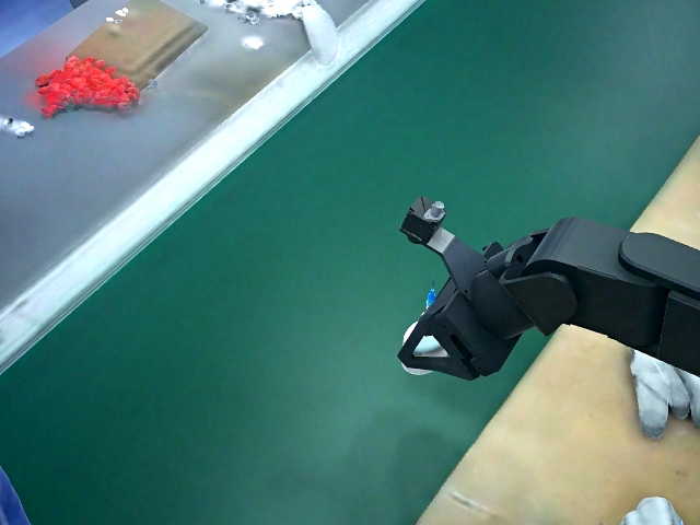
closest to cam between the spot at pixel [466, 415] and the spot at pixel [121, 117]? the spot at pixel [466, 415]
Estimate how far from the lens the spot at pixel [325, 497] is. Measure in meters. about 1.13 m
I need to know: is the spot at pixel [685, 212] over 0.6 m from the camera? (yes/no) yes
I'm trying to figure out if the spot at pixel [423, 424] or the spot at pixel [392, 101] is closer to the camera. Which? the spot at pixel [423, 424]
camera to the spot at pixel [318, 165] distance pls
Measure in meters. about 1.46 m
